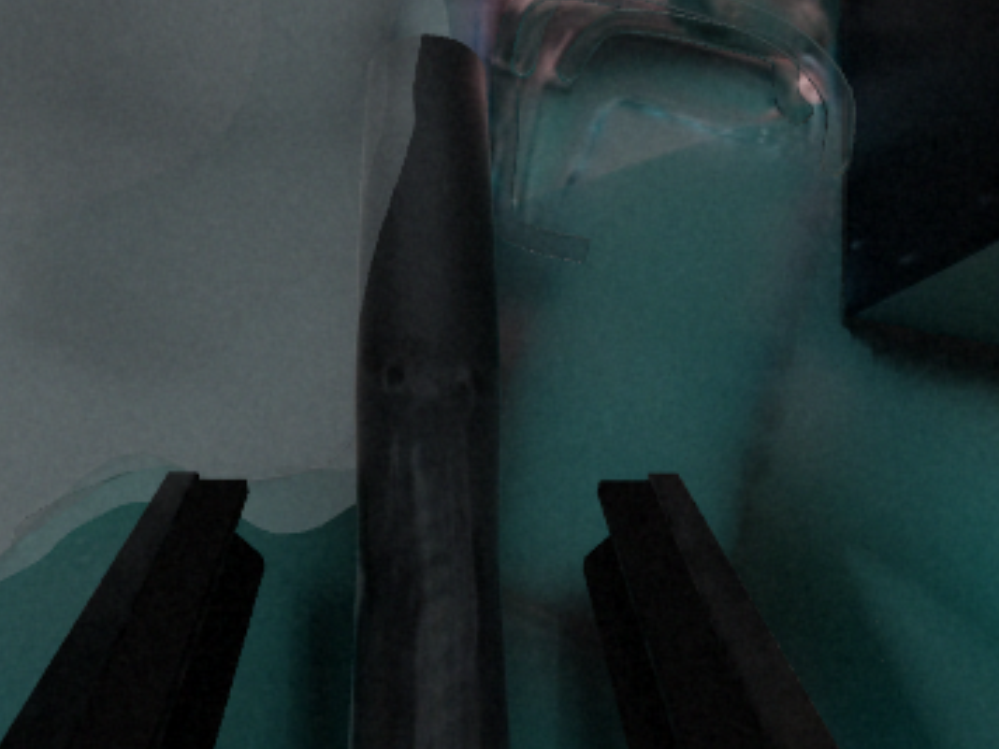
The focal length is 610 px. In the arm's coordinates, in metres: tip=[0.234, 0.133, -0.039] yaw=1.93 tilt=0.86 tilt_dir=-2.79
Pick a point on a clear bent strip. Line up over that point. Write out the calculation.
Clear bent strip: at (503, 108)
Where the gripper would land: (425, 515)
Error right in the picture ≈ 0.025 m
Error up in the picture ≈ 0.122 m
Picture right, in the arm's axes = (cos(yaw), sin(yaw)) = (cos(1.93), sin(1.93)) = (-0.352, 0.936)
Picture up, in the arm's axes = (-sin(yaw), cos(yaw)) = (-0.936, -0.352)
Move = error right × picture right + error up × picture up = 0.025 × (-0.352, 0.936) + 0.122 × (-0.936, -0.352) = (-0.123, -0.020) m
Target = tip + move = (0.234, 0.133) + (-0.123, -0.020) = (0.111, 0.113) m
Distance to move = √((-0.123)² + (-0.020)²) = 0.125 m
Already lined up (within 0.02 m)? 0.125 ≥ 0.02, so no
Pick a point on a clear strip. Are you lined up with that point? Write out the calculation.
Clear strip: at (826, 82)
Where the gripper would land: (425, 515)
Error right in the picture ≈ 0.131 m
Error up in the picture ≈ 0.137 m
Picture right, in the arm's axes = (cos(yaw), sin(yaw)) = (cos(1.93), sin(1.93)) = (-0.352, 0.936)
Picture up, in the arm's axes = (-sin(yaw), cos(yaw)) = (-0.936, -0.352)
Move = error right × picture right + error up × picture up = 0.131 × (-0.352, 0.936) + 0.137 × (-0.936, -0.352) = (-0.174, 0.074) m
Target = tip + move = (0.234, 0.133) + (-0.174, 0.074) = (0.060, 0.207) m
Distance to move = √((-0.174)² + 0.074²) = 0.189 m
Lined up (within 0.02 m)? 0.189 ≥ 0.02, so no
